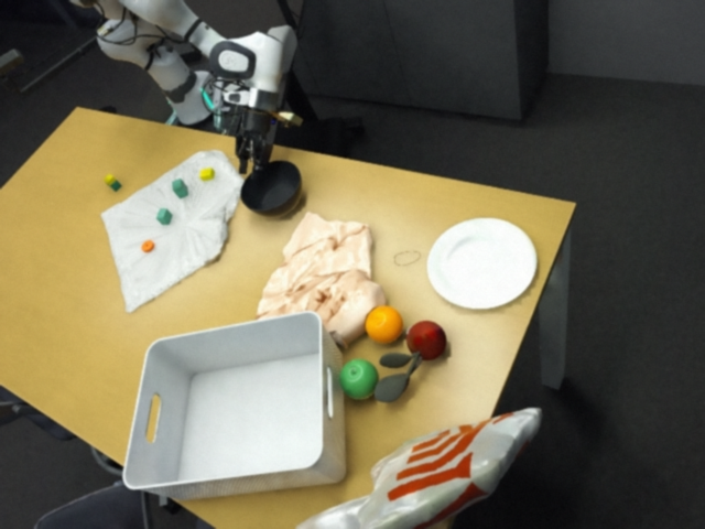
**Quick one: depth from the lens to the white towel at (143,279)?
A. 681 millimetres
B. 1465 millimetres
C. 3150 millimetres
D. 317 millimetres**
B.

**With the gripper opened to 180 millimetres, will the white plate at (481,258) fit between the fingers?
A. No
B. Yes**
A.

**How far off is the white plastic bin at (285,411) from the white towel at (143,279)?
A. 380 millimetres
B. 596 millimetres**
B.

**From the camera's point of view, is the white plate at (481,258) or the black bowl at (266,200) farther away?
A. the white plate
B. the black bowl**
B.

